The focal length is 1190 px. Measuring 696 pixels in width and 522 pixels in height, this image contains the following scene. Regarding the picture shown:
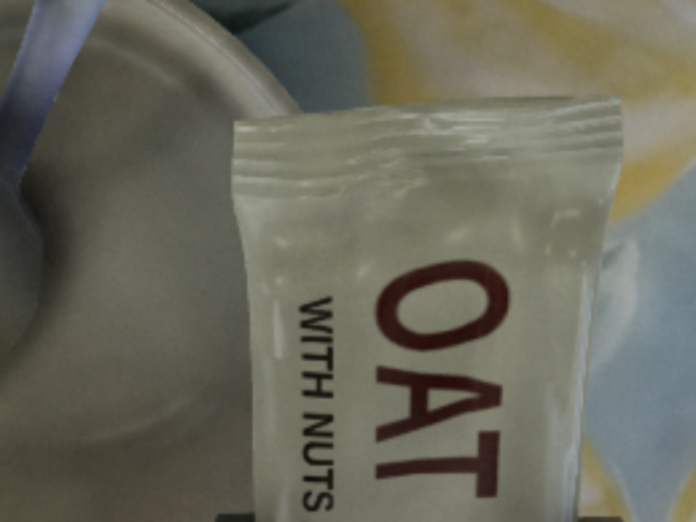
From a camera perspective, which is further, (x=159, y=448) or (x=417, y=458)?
(x=159, y=448)

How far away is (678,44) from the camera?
0.251 meters

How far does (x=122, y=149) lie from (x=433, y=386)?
0.141 meters

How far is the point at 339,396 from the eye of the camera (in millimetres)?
135

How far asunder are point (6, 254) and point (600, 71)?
133 millimetres

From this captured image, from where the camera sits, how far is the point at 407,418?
13.6 centimetres

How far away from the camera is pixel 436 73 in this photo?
0.842 ft

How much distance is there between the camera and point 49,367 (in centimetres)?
27.5

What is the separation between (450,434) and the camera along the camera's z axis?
138mm

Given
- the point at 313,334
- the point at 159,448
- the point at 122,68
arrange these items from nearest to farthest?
the point at 313,334 < the point at 122,68 < the point at 159,448

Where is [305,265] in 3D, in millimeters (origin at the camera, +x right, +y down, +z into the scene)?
(-5, 0, 131)

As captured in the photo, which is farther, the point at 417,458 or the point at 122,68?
the point at 122,68

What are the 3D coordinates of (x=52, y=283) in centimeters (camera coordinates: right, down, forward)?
(-6.6, 0.5, 26.8)

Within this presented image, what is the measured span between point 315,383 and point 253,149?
2.7 cm

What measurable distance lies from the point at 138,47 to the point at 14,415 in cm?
9.3

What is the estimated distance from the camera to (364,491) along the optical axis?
0.458ft

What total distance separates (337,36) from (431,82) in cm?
2.2

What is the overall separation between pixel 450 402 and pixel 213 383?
0.470 ft

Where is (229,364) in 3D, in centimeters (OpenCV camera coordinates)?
(-2.7, 2.3, 27.1)

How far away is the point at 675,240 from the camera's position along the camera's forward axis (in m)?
0.266

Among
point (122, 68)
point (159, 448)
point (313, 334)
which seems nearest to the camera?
point (313, 334)

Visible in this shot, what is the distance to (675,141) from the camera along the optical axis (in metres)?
0.259

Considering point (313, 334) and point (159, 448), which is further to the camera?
point (159, 448)
